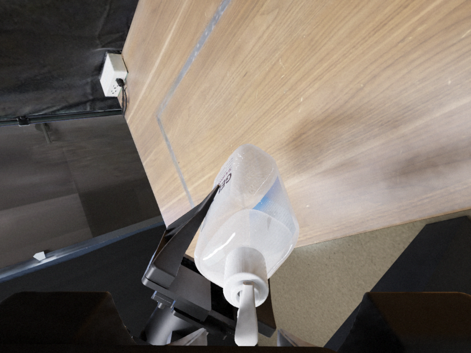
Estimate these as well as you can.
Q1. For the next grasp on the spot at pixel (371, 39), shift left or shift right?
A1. right

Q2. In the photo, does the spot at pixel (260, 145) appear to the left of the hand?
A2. no

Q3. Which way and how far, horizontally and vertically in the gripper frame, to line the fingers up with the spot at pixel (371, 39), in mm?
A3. right 161 mm, up 177 mm

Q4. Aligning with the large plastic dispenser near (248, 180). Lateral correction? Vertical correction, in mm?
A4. right 5 mm, up 46 mm

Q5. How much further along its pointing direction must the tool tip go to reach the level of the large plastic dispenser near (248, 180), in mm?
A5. about 115 mm

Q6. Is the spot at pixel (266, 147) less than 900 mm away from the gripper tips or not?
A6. yes

